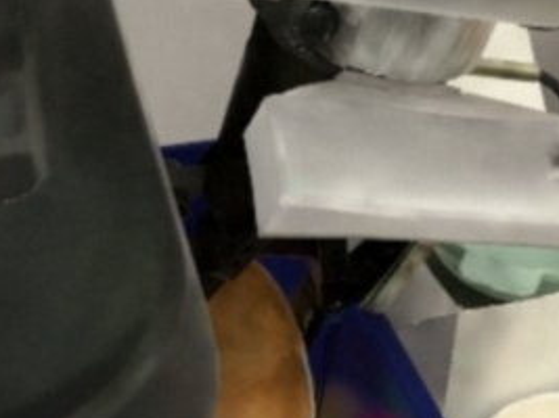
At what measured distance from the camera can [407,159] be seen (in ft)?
0.897

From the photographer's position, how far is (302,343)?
431 mm

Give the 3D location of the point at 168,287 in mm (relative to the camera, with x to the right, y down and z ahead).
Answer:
(-26, 19, 216)

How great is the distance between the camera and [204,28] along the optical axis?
4.302 feet

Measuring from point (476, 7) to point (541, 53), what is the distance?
1.434m

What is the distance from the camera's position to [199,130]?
55.59 inches

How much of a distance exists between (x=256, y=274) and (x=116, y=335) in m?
0.229

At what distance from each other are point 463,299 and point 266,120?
26.8 centimetres

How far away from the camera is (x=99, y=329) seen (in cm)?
20.4

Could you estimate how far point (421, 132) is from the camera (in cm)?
28.1

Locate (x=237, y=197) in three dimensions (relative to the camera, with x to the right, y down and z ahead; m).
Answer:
(-0.017, -0.004, 0.367)

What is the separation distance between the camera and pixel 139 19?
1267mm

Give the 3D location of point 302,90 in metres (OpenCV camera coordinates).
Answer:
(0.007, -0.035, 0.280)

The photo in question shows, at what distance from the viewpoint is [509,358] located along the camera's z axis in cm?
47.7

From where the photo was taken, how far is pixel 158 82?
1336 mm

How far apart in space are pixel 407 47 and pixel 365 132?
0.044 metres
